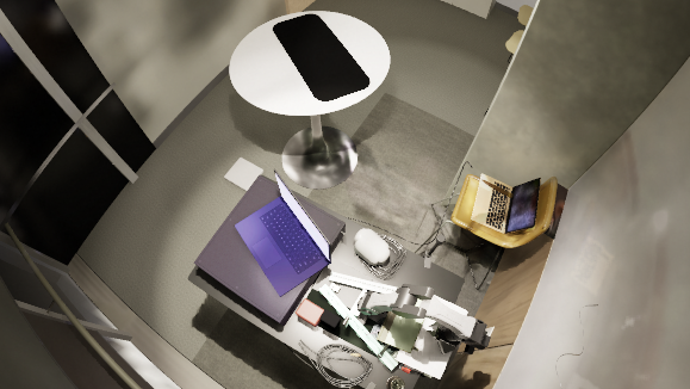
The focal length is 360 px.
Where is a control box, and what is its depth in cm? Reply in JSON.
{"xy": [218, 260], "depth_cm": 139.1}
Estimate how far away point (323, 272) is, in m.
1.475
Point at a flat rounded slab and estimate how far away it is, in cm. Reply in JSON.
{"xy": [311, 59], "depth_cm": 183.8}
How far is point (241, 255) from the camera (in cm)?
139.7
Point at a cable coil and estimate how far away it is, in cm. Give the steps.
Position in the image: (317, 360)
Endpoints: (321, 374), (344, 344)
Size in pixels = √((344 - 321)² + (374 - 344)²) = 38 px
Real size ≈ 14.9 cm
Distance from the camera = focal length × real size / size in pixels = 360 × 14.9 / 38 = 141.2 cm
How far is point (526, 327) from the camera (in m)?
1.361
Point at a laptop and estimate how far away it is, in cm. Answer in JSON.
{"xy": [299, 248], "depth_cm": 138.7}
